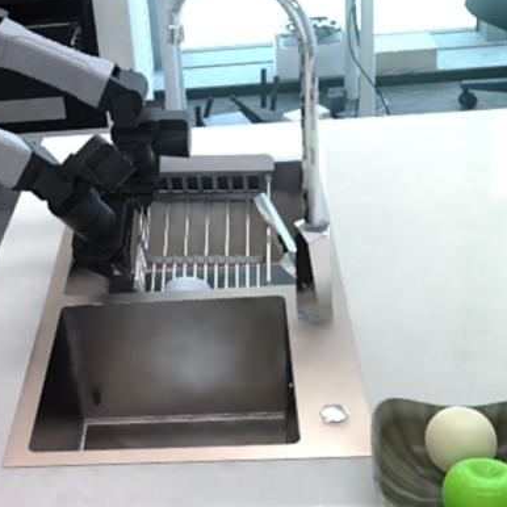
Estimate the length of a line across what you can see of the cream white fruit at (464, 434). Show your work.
True size ≈ 6.7 cm
Edge pixels: (425, 446), (492, 426)
Size in the image = √((492 - 425)² + (446 - 426)²) = 70 px
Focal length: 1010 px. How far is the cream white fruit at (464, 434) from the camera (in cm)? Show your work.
Depth = focal length · true size / size in the image = 1010 · 6.7 / 70 = 96.7 cm
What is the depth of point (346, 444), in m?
1.095
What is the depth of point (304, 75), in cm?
116.1
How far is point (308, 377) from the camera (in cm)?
120.3
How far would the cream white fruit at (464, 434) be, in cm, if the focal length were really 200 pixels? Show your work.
Depth = focal length · true size / size in the image = 200 · 6.7 / 70 = 19.1 cm
